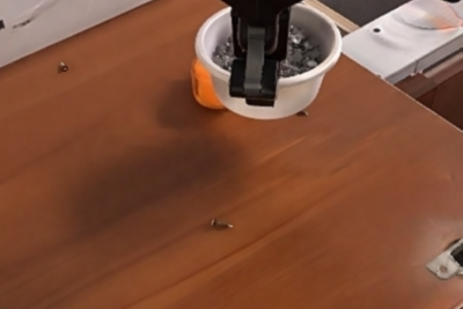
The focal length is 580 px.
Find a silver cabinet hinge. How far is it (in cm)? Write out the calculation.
Pixel: (454, 263)
Endpoints: (443, 252), (459, 274)
Apparent span = sqrt((459 - 443)^2 + (274 - 252)^2) = 27 px
Real span: about 1.9 cm
Depth = focal length * real span / apparent span = 580 * 1.9 / 27 = 40.8 cm
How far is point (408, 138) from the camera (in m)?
0.511
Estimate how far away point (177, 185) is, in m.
0.502
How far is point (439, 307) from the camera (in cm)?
40.2
